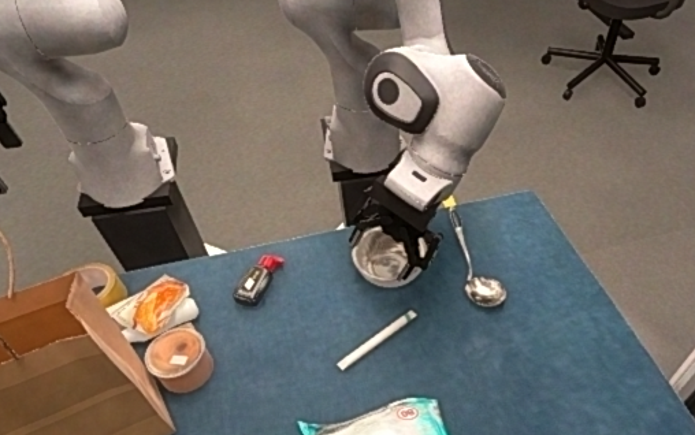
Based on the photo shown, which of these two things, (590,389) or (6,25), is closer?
(590,389)

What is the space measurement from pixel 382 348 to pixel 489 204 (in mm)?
410

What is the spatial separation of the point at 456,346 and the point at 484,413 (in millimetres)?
125

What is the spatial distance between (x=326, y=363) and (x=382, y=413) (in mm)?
142

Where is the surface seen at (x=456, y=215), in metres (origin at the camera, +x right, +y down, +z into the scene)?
(0.227, -0.001, 1.019)

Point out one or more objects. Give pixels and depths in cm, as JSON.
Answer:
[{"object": "silver ladle", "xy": [476, 286], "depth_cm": 90.0}]

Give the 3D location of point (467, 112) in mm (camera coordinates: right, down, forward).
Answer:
(154, -127, 640)

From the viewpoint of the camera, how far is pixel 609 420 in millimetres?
696

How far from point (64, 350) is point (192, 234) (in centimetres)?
72.0

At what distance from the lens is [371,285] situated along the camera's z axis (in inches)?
36.82

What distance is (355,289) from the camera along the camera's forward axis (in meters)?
0.93

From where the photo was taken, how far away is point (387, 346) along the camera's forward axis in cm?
83.7

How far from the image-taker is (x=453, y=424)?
72.4 centimetres

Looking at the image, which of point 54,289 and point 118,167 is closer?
point 54,289

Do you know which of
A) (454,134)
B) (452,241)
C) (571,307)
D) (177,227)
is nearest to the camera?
(454,134)

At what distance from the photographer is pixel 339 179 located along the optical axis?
1154mm

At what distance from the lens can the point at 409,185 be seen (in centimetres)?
66.6

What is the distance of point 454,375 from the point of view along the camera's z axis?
783 millimetres
